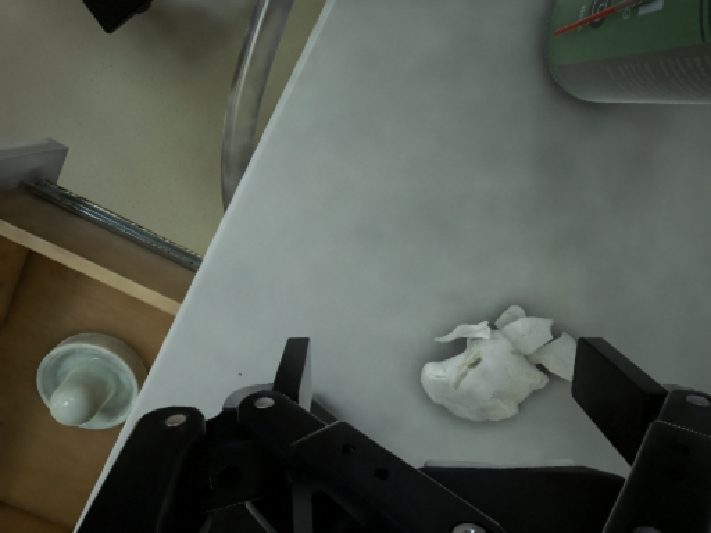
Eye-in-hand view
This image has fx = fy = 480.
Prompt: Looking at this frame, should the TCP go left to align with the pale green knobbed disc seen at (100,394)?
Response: Yes

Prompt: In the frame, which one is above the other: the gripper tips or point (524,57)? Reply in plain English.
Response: Point (524,57) appears above the gripper tips in the frame.

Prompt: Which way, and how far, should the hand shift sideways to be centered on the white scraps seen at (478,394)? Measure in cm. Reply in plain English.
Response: The lateral offset of the white scraps seen at (478,394) from the gripper fingertips is 4.7 centimeters to the right.

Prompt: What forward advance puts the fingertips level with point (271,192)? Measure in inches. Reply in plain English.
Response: Ignoring sideways offset, point (271,192) is ahead of the fingertips along the gripper's axis by 4.8 inches.

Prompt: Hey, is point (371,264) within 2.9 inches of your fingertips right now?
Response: No

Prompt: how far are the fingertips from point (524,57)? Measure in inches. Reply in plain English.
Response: The distance from the fingertips to point (524,57) is 6.8 inches.

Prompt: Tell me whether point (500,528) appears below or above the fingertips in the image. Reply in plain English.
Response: Point (500,528) appears below the fingertips in the image.

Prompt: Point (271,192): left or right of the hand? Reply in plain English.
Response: To center on point (271,192), the arm must translate left.

